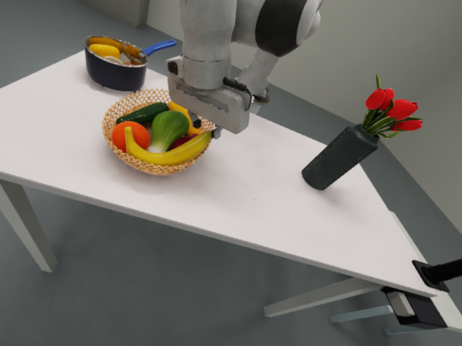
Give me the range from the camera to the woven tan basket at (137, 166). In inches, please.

15.7in

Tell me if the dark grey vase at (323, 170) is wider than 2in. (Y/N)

Y

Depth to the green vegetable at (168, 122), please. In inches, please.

19.1in

